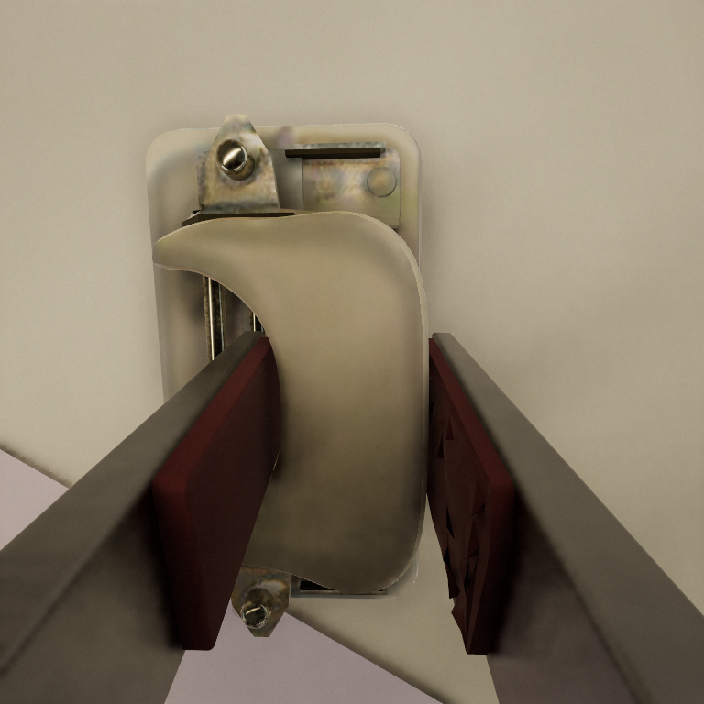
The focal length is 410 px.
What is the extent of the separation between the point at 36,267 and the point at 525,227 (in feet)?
0.443

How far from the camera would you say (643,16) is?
111 mm

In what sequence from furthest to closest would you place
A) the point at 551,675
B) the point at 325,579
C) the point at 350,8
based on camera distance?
the point at 350,8
the point at 325,579
the point at 551,675

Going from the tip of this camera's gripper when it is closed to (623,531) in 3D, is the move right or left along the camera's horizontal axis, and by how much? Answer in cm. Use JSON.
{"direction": "right", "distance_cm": 2.0}

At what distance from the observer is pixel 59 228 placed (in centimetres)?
11.1

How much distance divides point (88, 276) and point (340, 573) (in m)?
0.101

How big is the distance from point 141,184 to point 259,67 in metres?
0.044

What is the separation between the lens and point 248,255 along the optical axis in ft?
0.216

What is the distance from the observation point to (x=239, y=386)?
54 mm

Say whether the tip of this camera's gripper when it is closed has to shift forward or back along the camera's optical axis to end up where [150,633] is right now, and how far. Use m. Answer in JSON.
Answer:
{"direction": "back", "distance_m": 0.043}

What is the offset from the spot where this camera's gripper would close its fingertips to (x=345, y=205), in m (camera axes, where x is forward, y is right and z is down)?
(0.003, 0.000, -0.036)

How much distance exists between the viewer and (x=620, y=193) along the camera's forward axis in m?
0.116

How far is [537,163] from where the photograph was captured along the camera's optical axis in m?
0.114

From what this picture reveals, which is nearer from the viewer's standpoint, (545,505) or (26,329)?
(545,505)

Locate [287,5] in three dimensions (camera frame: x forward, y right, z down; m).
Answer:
(0.108, -0.017, -0.090)

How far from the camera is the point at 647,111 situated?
11.4 centimetres

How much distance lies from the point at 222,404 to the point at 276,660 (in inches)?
4.46

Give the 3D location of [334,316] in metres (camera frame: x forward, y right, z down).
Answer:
(0.060, -0.003, -0.005)

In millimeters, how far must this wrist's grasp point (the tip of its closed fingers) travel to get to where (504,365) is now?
61

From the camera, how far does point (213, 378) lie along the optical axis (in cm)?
5.5

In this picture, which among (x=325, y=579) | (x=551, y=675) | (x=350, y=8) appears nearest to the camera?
(x=551, y=675)

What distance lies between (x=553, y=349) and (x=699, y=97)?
0.080 metres

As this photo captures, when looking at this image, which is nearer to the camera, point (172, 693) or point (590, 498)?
point (590, 498)

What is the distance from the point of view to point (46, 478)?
115mm

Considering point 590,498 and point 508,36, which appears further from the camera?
point 508,36

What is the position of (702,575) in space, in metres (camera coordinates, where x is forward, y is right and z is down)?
(0.128, 0.109, 0.070)

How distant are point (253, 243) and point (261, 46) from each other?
7.7cm
